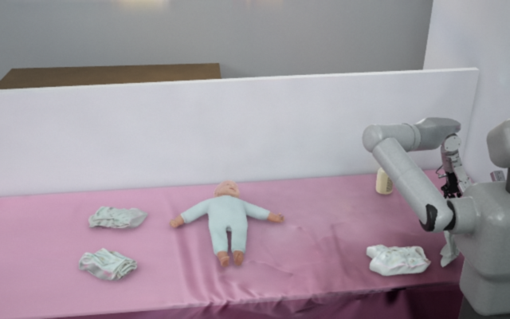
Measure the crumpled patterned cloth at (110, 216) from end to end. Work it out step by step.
Actual span ≈ 22.4 cm
Endpoints: (89, 216), (144, 218)
Span in the image = √((144 − 89)² + (218 − 216)²) = 55 px
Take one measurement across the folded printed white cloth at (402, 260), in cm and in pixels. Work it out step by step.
Actual span ≈ 21.2 cm
Endpoints: (371, 260), (428, 260)
Span in the image = 428 − 371 = 57 px
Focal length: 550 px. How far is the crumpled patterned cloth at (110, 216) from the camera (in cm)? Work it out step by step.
Distance = focal length × actual span / span in the image = 550 × 22.4 / 55 = 224.0 cm
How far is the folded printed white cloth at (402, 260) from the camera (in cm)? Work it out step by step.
Distance = focal length × actual span / span in the image = 550 × 21.2 / 57 = 204.6 cm
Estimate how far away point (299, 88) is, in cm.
241.9
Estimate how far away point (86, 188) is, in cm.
250.2
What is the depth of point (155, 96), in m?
2.35
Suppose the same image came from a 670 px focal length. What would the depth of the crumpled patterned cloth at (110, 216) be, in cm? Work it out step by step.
Distance = focal length × actual span / span in the image = 670 × 22.4 / 55 = 272.9 cm
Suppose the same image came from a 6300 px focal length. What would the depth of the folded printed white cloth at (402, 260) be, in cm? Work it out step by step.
Distance = focal length × actual span / span in the image = 6300 × 21.2 / 57 = 2343.2 cm
